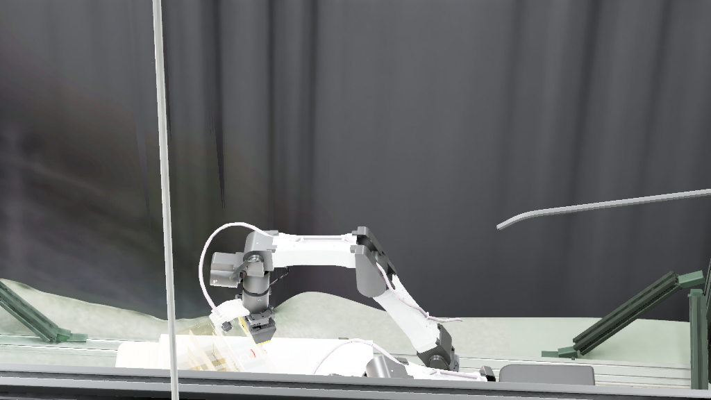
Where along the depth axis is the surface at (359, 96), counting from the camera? 5.14 metres
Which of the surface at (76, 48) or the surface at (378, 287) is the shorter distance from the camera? The surface at (378, 287)
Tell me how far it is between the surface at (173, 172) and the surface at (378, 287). 1.09 metres
